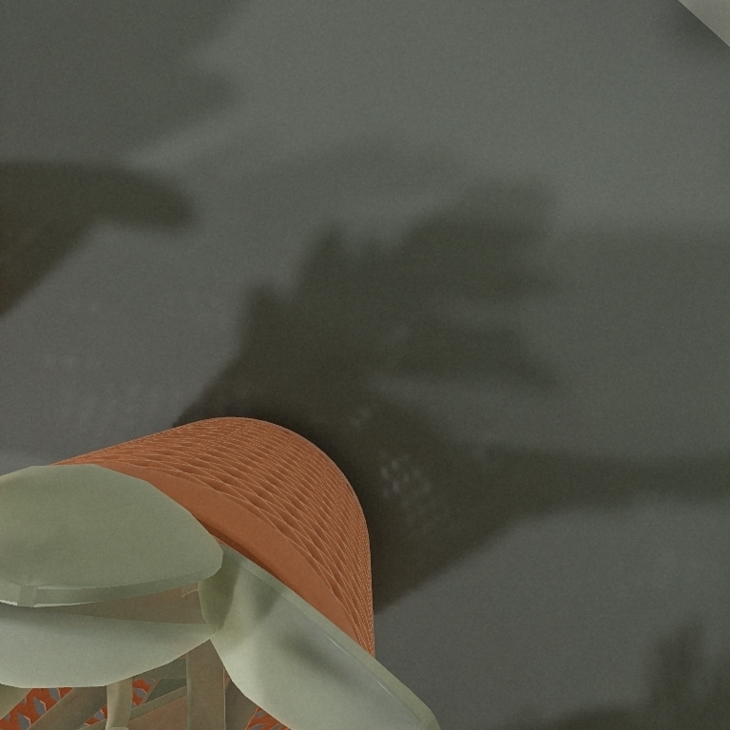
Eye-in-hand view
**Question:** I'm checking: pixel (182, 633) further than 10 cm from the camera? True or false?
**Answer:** False

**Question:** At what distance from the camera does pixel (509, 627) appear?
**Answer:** Approx. 20.6 cm

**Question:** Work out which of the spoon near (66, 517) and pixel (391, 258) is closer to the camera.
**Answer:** The spoon near (66, 517)

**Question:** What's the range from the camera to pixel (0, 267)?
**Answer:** Approx. 20.6 cm

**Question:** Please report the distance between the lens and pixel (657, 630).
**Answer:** Approx. 20.4 cm

